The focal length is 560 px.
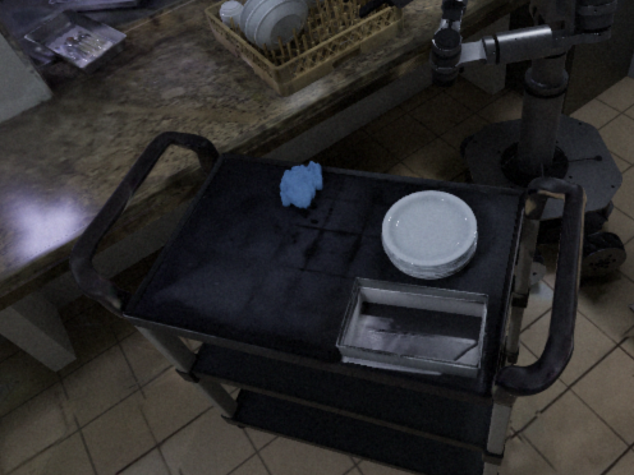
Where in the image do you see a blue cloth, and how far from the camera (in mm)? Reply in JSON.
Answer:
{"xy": [306, 181], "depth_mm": 1379}

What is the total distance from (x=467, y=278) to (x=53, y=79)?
5.402 ft

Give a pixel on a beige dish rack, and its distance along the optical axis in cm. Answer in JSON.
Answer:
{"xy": [390, 27], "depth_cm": 178.0}

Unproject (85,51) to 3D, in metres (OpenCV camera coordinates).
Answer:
(-0.830, -0.674, 2.088)

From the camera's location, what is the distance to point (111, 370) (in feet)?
7.477

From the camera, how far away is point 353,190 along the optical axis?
1.391 m

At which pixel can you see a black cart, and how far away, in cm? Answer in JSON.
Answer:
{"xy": [243, 312], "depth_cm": 123.9}

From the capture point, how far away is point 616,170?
1938 millimetres

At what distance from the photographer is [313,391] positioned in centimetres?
147.1

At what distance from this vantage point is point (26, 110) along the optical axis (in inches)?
75.94

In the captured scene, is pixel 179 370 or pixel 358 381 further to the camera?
pixel 179 370

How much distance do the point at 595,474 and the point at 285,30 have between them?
1.694m

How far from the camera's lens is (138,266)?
257.9cm

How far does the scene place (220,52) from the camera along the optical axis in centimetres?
194.7

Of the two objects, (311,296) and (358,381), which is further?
(358,381)

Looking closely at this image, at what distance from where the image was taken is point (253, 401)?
6.231 feet

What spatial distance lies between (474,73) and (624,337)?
1529 mm

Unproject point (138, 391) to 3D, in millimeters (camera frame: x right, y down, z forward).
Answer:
(-664, 580, 2197)

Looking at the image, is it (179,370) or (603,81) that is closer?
(179,370)

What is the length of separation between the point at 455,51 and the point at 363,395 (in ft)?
2.847
